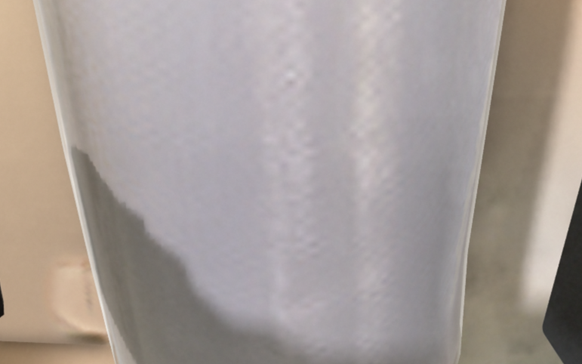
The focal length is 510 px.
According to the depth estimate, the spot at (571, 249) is 6.4 cm from the camera.
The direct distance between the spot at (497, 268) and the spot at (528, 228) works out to 1.6 cm.
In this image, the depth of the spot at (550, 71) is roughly 13.6 cm.
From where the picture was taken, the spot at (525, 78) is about 13.7 cm away.
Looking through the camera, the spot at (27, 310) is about 16.4 cm away.
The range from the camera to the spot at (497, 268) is 16.0 cm.
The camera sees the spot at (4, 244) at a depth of 15.4 cm.
